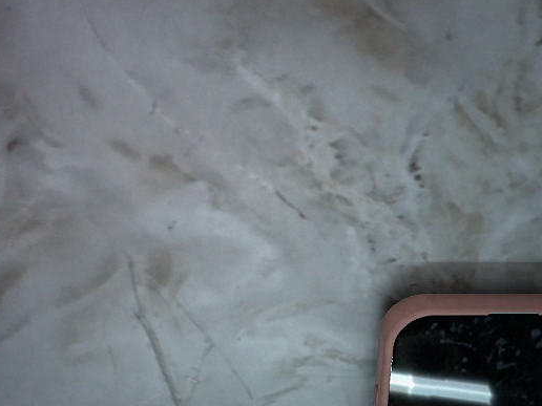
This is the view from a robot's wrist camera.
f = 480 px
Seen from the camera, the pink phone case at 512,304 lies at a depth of 14.5 centimetres.
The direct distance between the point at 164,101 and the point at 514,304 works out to 12.0 centimetres.
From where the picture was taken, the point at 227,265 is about 15.3 centimetres away.
